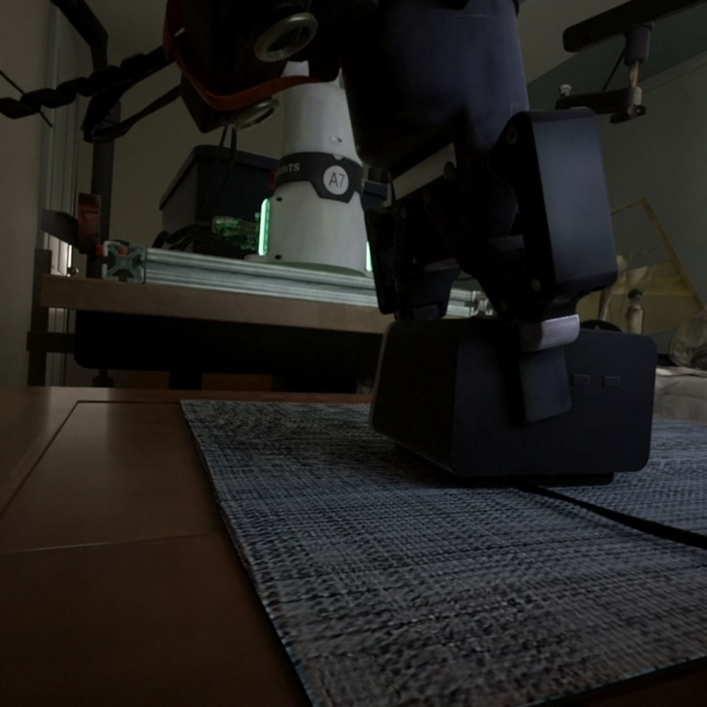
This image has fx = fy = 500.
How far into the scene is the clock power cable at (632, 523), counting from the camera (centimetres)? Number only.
15.4
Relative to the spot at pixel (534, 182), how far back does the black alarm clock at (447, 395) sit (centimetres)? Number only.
3.2
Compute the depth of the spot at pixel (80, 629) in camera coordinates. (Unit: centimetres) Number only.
9.0
